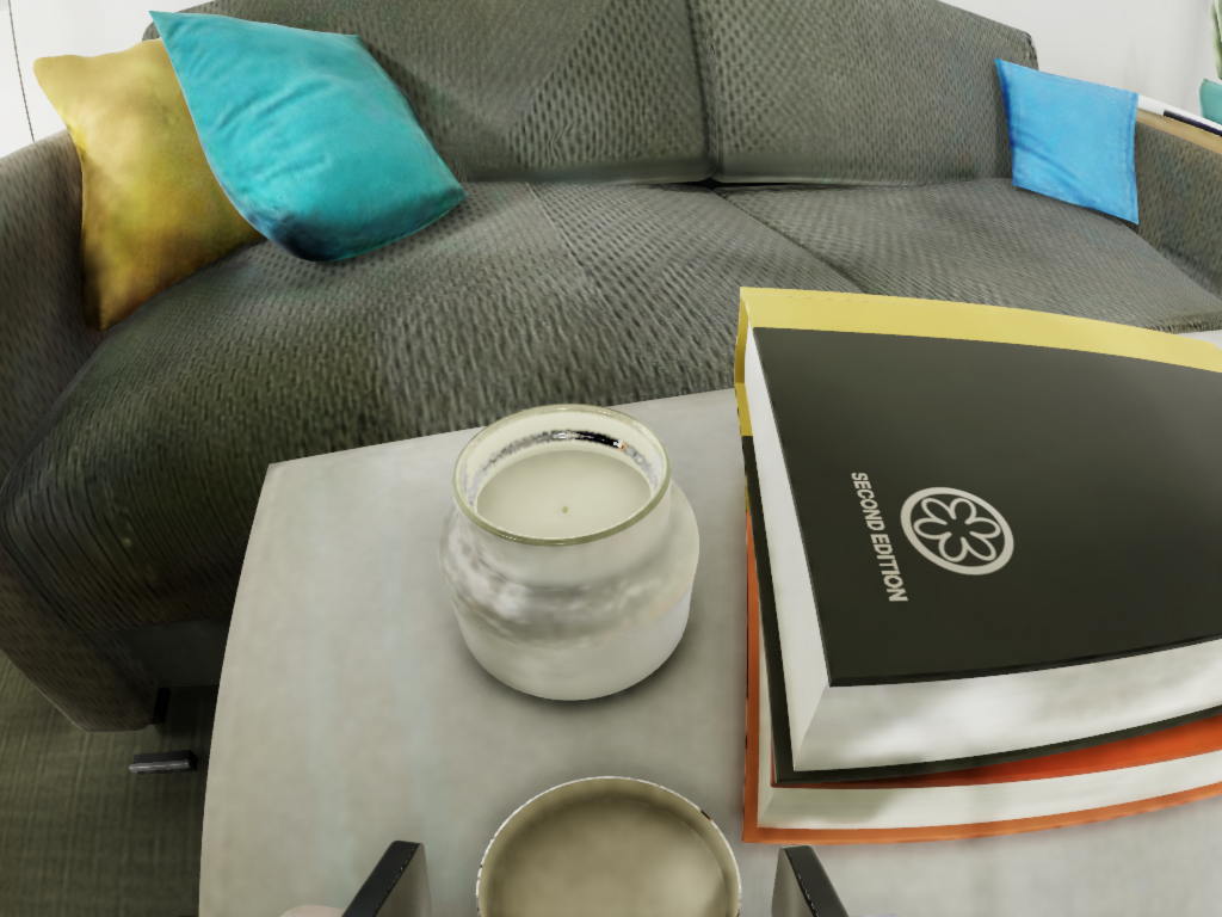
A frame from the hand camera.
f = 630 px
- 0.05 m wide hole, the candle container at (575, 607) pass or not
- no
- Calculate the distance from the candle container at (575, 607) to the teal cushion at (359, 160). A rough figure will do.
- Looks like 0.49 m.
